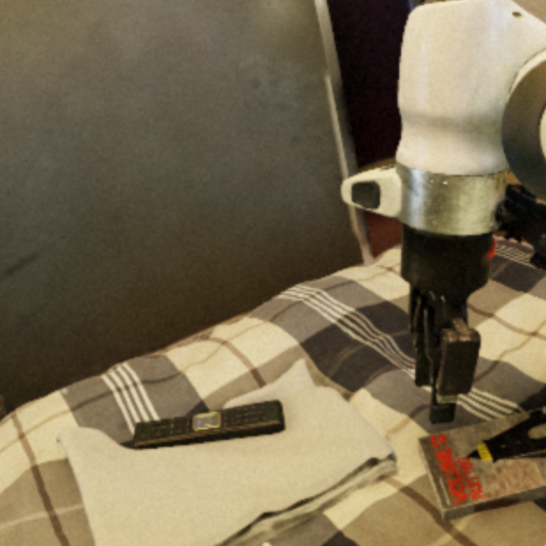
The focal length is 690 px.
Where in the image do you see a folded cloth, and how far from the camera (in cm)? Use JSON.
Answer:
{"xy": [163, 536], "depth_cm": 61.7}

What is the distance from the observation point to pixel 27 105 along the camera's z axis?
185.3 cm

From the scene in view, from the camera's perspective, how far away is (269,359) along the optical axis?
0.906 m

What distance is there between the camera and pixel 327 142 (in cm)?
237.2

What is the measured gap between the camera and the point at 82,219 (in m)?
2.020

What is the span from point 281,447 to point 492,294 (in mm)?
402

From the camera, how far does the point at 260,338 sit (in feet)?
3.076

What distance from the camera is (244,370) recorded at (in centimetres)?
88.9

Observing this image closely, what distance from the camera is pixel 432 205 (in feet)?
1.621

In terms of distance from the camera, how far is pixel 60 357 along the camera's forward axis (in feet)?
6.854

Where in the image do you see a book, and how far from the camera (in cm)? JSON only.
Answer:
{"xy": [456, 470], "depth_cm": 63.2}

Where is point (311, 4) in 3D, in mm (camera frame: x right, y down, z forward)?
(124, -907, 2205)

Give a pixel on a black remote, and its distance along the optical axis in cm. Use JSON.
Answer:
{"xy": [218, 424], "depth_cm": 80.6}

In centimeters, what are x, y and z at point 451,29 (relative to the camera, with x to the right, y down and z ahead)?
(12.1, -16.9, 44.4)

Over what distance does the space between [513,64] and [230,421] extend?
1.745 feet
